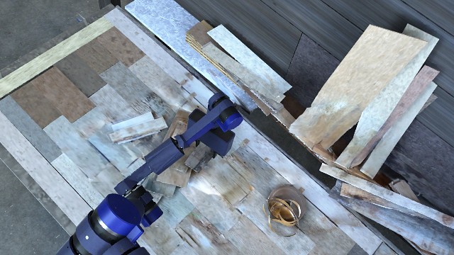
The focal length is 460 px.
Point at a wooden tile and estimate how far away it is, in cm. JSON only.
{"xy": [151, 182], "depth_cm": 148.7}
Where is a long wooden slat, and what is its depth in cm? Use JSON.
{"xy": [387, 196], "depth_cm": 148.2}
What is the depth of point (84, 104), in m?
1.61
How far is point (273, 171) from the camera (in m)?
1.58
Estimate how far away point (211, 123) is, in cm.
125.6
